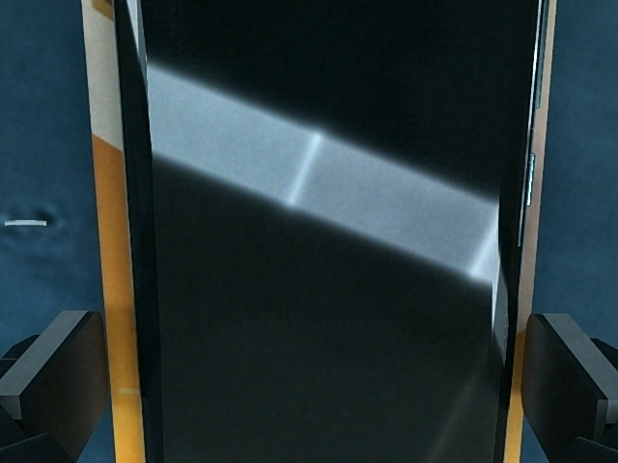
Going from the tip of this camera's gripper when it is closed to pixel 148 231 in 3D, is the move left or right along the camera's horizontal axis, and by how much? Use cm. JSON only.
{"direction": "left", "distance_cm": 3.1}

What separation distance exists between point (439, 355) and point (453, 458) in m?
0.023

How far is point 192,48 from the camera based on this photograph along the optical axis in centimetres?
12.3

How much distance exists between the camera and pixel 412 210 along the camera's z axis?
0.131m

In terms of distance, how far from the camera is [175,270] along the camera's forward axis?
5.30 inches

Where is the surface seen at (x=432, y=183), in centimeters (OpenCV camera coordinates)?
(2.2, -0.9, 12.9)

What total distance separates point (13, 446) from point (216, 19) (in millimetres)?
74

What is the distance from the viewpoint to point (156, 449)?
0.477 feet

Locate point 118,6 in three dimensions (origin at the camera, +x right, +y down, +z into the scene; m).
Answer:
(-0.032, -0.038, 0.123)

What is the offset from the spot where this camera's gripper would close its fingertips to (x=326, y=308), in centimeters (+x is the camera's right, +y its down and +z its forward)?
(0.2, -0.9, -1.6)

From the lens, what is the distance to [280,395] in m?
0.141

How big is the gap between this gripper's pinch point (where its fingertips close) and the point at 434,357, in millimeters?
27

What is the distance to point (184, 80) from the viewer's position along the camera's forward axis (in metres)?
0.125

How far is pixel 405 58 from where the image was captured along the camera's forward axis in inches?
4.86

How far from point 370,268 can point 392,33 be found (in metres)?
0.042

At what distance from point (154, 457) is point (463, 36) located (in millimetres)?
100

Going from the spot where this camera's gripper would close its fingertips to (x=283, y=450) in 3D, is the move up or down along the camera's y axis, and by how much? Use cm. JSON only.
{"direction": "down", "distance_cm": 2.0}

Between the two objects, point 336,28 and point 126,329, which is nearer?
point 336,28

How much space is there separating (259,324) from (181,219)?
2.5cm

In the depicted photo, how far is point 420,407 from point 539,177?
5.0cm

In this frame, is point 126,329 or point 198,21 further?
point 126,329

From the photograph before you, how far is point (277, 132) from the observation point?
0.127 m

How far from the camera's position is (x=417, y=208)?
0.429 ft

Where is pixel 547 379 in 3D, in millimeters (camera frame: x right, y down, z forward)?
(43, 27, 132)
